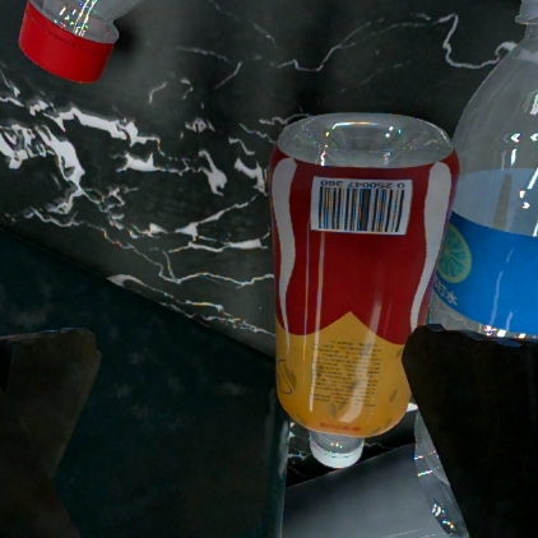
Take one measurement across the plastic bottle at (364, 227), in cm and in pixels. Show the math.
Physical size ~ 14.3 cm
Edges: (364, 113), (364, 438)
Size in pixels = 438 - 113 = 325 px
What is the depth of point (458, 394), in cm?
9.9
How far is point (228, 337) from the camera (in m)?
0.28
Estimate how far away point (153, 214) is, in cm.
24.9
